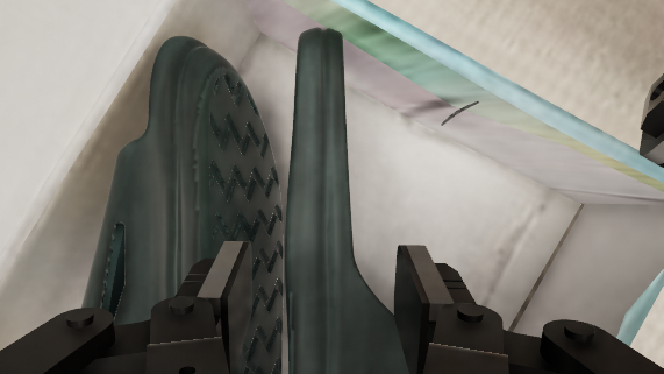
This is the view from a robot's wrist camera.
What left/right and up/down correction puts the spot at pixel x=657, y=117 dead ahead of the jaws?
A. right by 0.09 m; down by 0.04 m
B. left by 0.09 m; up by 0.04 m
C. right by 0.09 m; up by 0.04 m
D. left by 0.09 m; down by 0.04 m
C. right by 0.09 m; up by 0.04 m
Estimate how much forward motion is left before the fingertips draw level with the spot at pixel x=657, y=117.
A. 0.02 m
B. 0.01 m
A. 0.02 m
